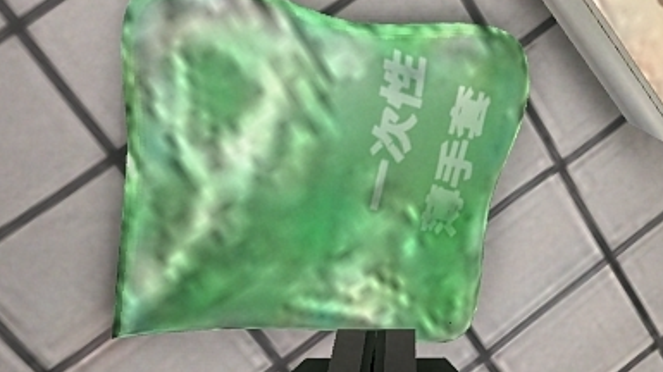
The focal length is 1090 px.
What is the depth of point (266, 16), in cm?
26.2
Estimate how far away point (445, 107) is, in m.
0.278
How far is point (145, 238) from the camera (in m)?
0.264
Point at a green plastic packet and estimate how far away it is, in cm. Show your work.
Position in the image: (398, 131)
Edges: (127, 154), (504, 166)
Size in pixels = √((504 - 127)² + (166 - 154)²) = 377 px
True size ≈ 9.6 cm
Depth = focal length × true size / size in pixels = 1090 × 9.6 / 377 = 27.8 cm
